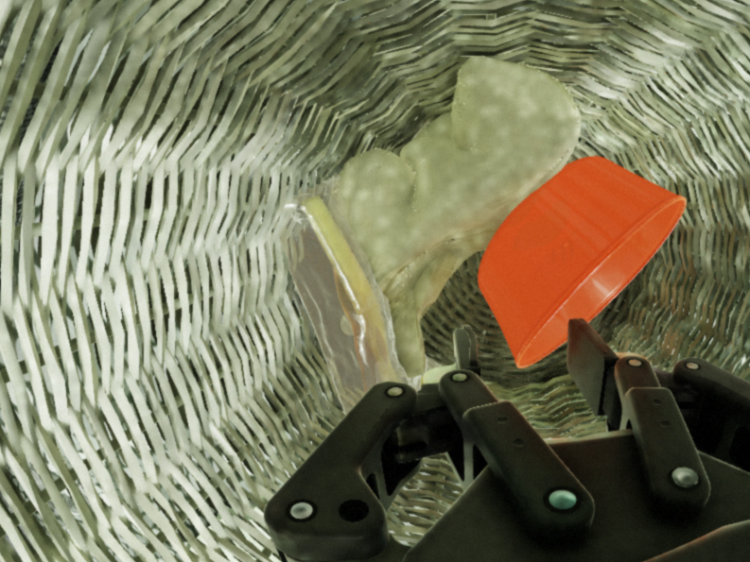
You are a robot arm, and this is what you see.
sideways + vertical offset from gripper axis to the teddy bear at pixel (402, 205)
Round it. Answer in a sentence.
Lining up the fingers on the teddy bear at pixel (402, 205) means moving them 5 cm to the left and 5 cm up.
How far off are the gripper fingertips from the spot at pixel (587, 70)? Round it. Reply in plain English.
Distance from the fingertips to the spot at pixel (587, 70): 13 cm.
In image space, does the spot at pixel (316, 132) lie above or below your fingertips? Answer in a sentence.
In the frame, the spot at pixel (316, 132) is above the fingertips.
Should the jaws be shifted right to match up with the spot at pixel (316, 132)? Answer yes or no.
no
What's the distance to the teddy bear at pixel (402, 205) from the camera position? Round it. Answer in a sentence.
The range from the camera to the teddy bear at pixel (402, 205) is 18 cm.
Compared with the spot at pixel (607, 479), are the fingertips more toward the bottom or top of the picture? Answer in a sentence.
The fingertips are closer to the top edge than the spot at pixel (607, 479).
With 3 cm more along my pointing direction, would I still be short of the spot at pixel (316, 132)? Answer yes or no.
no
